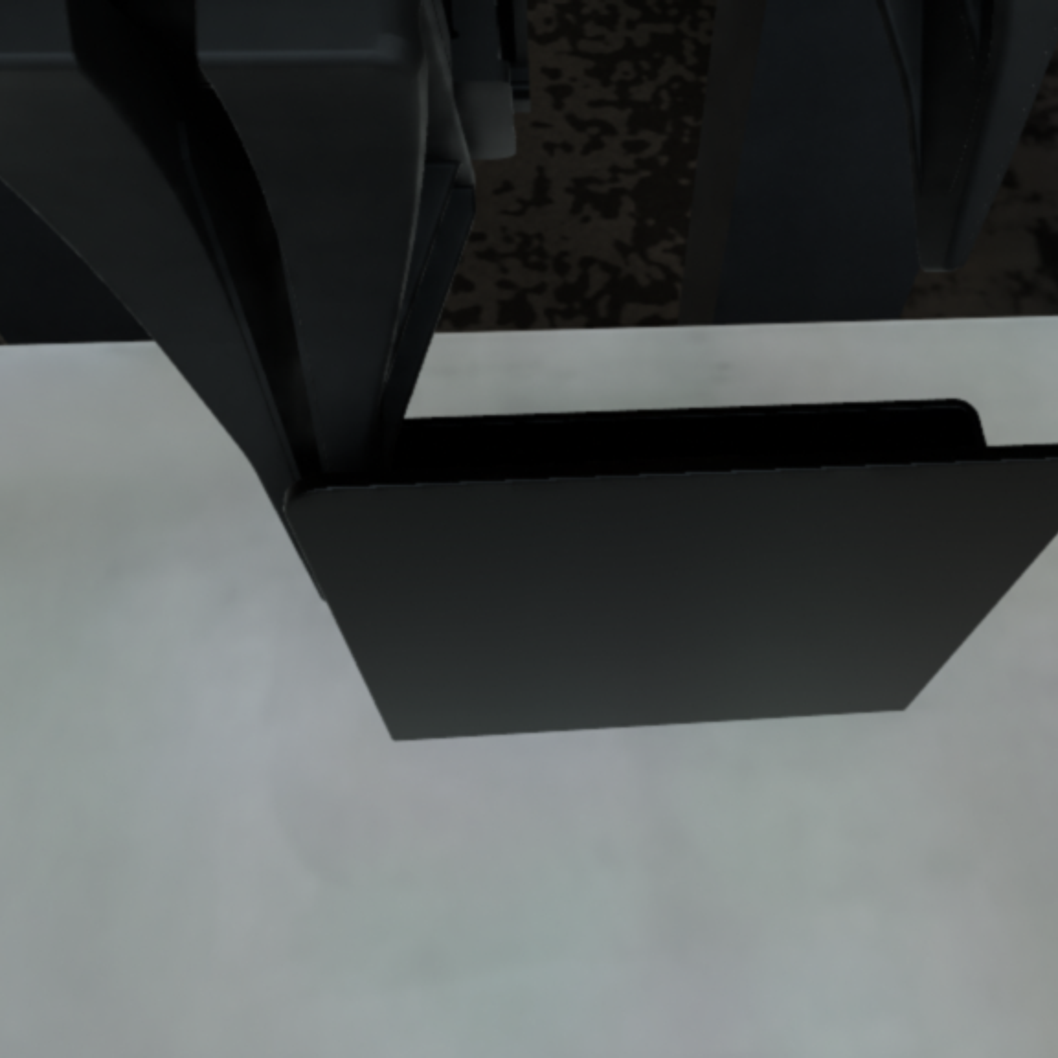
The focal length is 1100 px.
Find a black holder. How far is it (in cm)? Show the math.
Position in the image: (594, 588)
Opposite edges: (318, 584), (1052, 540)
Apparent size = sqrt((1052 - 318)^2 + (584 - 540)^2) = 735 px
Physical size ≈ 12.4 cm
Depth = focal length * physical size / apparent size = 1100 * 12.4 / 735 = 18.6 cm
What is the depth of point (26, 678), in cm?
33.2
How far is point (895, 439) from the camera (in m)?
0.228
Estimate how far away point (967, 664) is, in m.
0.347
